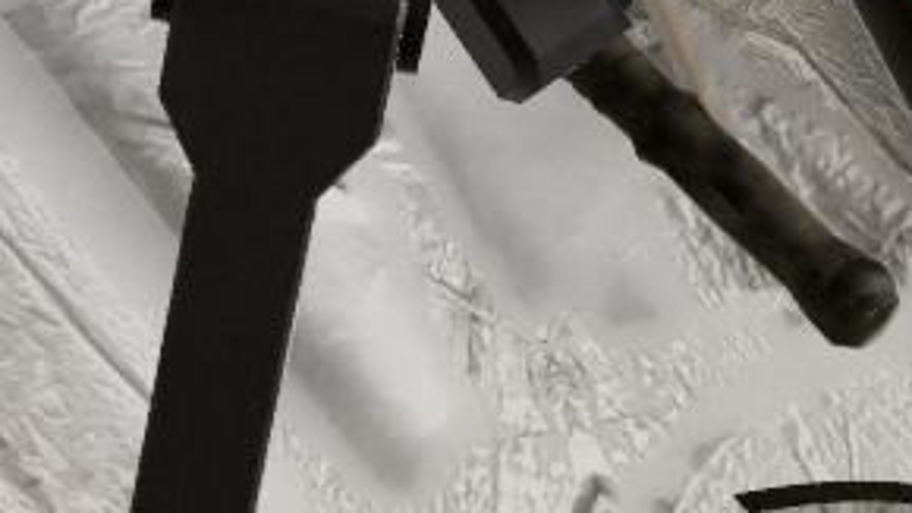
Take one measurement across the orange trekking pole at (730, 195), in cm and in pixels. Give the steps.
Actual size ≈ 2.7 cm
Edges: (708, 219), (763, 162)
Size in pixels = √((763 − 708)² + (219 − 162)²) = 79 px
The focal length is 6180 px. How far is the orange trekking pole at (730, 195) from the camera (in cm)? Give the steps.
Depth = focal length × actual size ÷ size in pixels = 6180 × 2.7 ÷ 79 = 211.2 cm
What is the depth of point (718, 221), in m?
2.119
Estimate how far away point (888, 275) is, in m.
2.094
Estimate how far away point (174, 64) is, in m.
1.859
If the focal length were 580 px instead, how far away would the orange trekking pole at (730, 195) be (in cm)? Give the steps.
Depth = focal length × actual size ÷ size in pixels = 580 × 2.7 ÷ 79 = 19.8 cm
